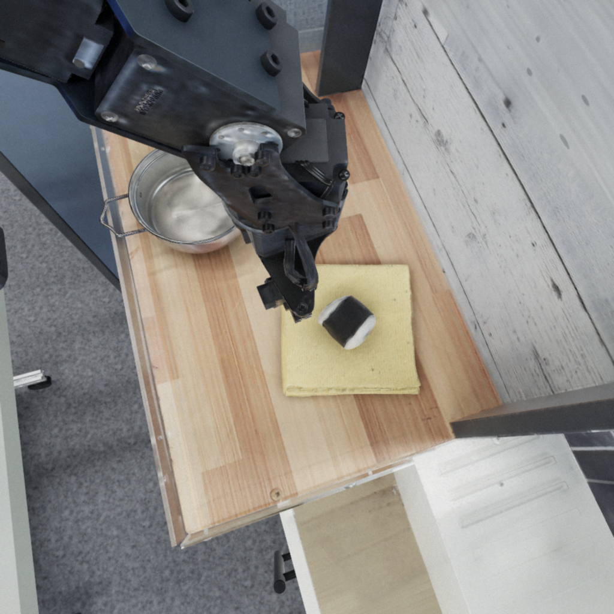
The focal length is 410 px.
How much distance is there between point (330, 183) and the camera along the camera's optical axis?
13.8cm

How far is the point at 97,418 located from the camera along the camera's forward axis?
0.86 metres

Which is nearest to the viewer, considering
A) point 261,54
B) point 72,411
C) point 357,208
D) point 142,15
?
point 142,15

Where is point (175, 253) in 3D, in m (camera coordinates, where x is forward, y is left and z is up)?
(0.341, 0.108, 0.044)

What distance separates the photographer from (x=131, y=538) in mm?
792

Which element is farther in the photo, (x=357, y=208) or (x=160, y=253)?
(x=357, y=208)

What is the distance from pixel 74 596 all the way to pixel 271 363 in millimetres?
766

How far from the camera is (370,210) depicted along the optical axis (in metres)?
0.37

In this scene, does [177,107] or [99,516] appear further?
[99,516]

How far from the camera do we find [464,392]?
321 millimetres

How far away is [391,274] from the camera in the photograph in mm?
339

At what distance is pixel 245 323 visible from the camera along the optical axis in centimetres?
32.6

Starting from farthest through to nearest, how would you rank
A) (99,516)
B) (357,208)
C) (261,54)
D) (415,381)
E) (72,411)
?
1. (72,411)
2. (99,516)
3. (357,208)
4. (415,381)
5. (261,54)

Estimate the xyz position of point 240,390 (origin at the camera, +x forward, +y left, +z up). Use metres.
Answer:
(0.309, 0.050, -0.063)

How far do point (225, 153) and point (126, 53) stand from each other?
3.6 centimetres

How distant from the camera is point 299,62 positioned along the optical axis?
11.3 cm

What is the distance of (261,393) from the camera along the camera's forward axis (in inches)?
12.18

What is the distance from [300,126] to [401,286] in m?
0.24

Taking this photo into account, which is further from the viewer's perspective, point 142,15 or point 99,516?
point 99,516

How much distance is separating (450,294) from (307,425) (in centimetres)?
16.1

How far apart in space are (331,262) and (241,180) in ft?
0.75

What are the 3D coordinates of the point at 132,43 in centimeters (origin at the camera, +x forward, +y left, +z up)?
(8.1, 3.4, 5.2)

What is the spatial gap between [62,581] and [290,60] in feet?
3.20
